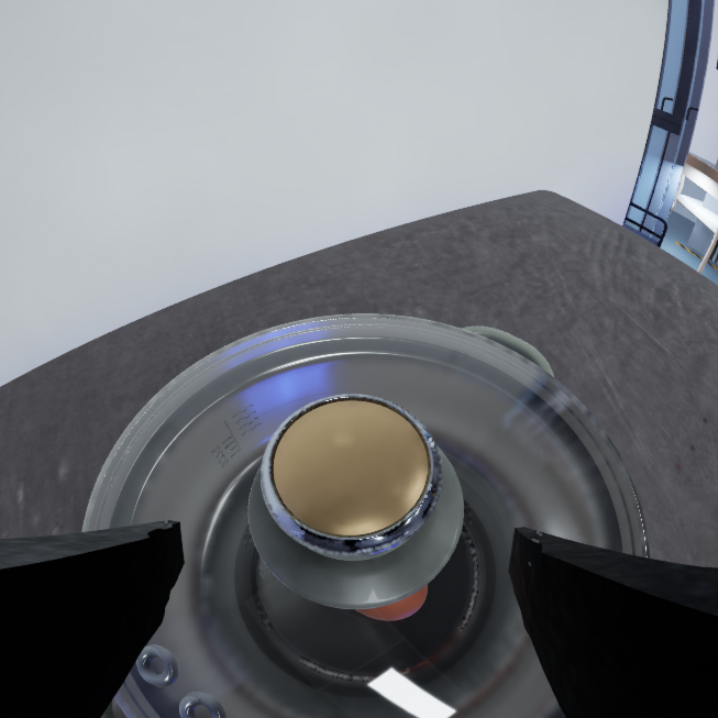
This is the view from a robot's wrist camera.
Prompt: Farther one, the surface at (600,383) or the surface at (461,235)?
Response: surface at (461,235)

Prompt: From where this photo was taken, how far away is the surface at (25,521)? In centimetres, please.
Response: 23

Prompt: Tell me how much more distant the surface at (65,382) is than the surface at (661,424). In centimetres, please.
Response: 7

